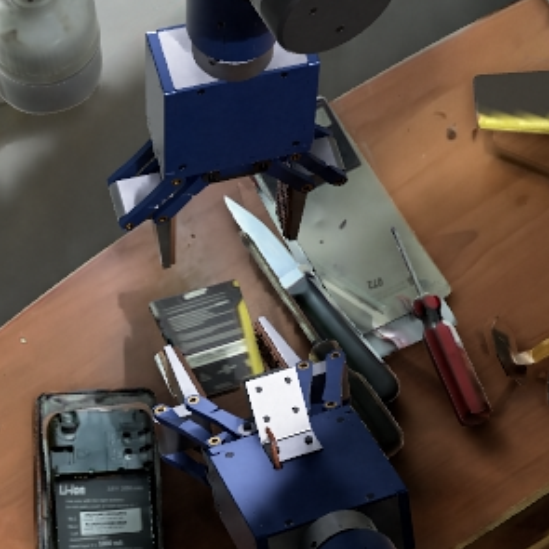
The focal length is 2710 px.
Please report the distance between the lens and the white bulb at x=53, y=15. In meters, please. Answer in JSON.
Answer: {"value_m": 1.65}
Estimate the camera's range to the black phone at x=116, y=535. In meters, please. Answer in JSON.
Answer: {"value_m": 1.50}
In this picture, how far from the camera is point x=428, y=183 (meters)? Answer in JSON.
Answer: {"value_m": 1.64}
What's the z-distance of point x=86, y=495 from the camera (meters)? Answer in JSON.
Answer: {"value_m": 1.51}
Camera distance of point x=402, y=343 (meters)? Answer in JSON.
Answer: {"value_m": 1.58}
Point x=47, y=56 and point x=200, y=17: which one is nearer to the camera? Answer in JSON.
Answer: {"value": "point x=200, y=17"}
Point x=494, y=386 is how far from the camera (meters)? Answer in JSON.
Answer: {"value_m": 1.57}
